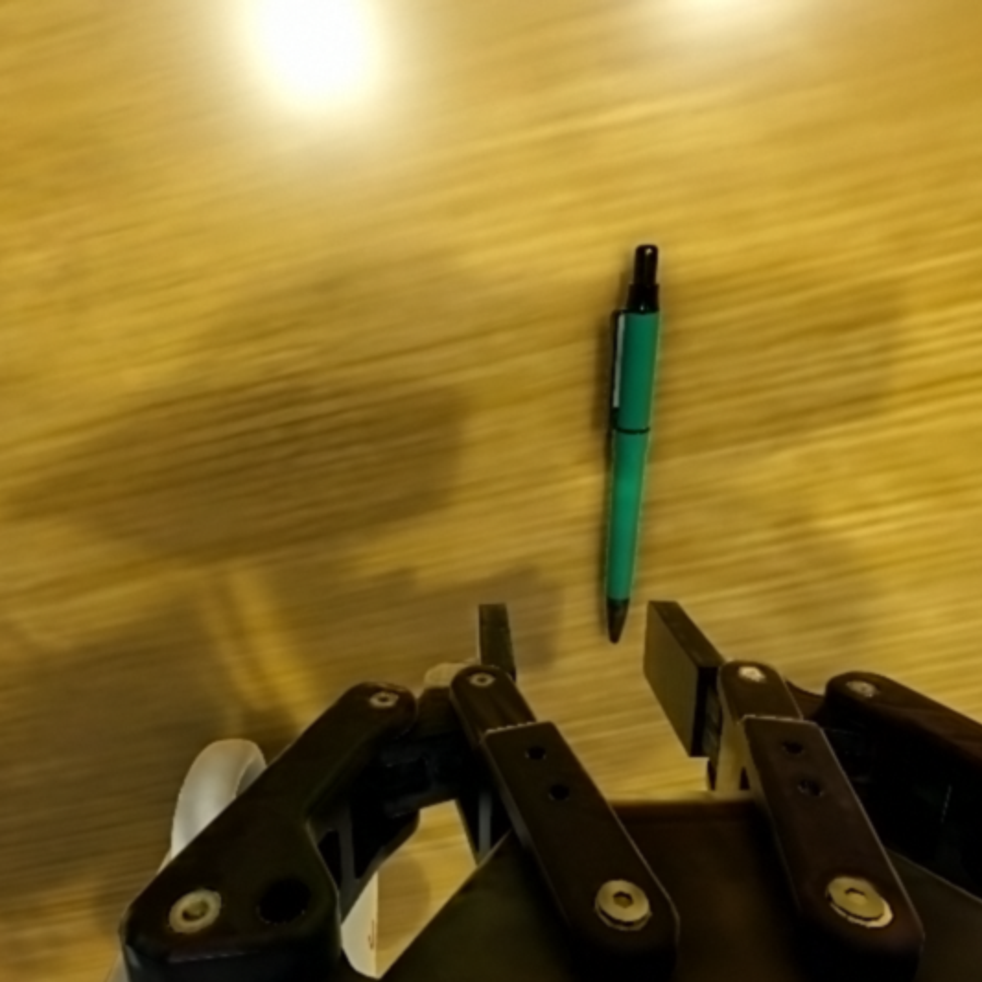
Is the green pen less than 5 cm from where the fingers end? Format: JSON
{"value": false}

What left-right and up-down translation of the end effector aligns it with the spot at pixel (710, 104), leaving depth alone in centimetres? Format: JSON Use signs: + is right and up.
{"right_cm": 4.0, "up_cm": 13.5}

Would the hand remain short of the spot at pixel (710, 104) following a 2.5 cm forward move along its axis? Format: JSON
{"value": true}

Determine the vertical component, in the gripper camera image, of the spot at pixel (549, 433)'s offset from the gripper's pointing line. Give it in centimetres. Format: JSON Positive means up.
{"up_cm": 4.3}

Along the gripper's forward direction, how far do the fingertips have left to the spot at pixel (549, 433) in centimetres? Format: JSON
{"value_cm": 6.2}

